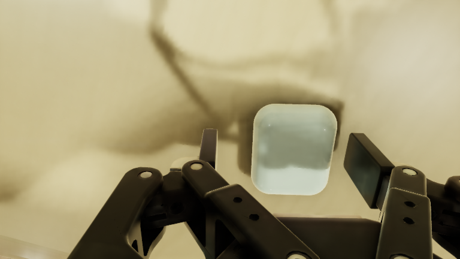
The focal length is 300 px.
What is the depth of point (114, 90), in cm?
16.7
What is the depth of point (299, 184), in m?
0.164
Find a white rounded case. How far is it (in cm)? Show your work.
Pixel: (288, 135)
Edge pixels: (291, 194), (296, 104)
Size in pixels = sqrt((296 - 291)^2 + (194 - 104)^2) = 90 px
True size: about 5.0 cm
Distance from the camera = focal length * true size / size in pixels = 300 * 5.0 / 90 = 16.7 cm
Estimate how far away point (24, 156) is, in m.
0.186
